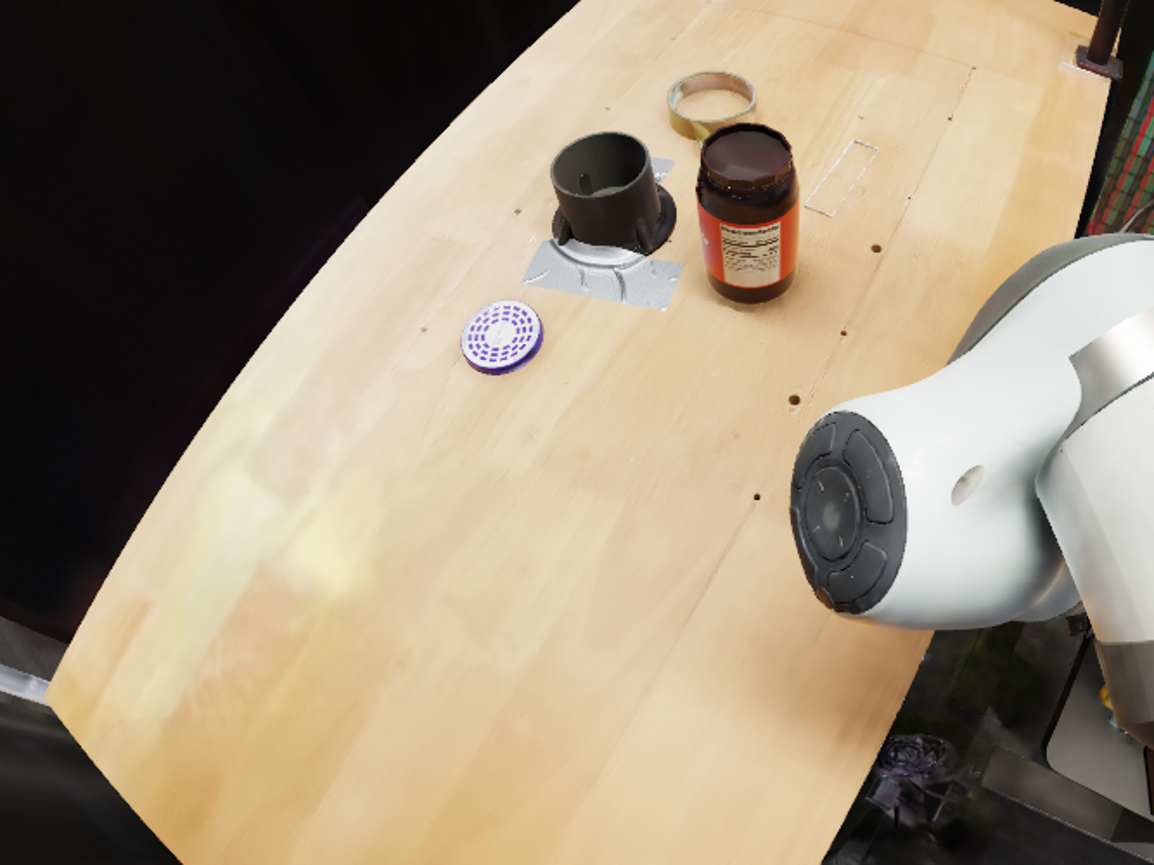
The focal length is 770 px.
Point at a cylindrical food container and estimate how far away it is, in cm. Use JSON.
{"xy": [756, 192], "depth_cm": 45.7}
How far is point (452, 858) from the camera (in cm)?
43.1
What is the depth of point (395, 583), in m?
0.509
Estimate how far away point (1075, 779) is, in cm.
41.8
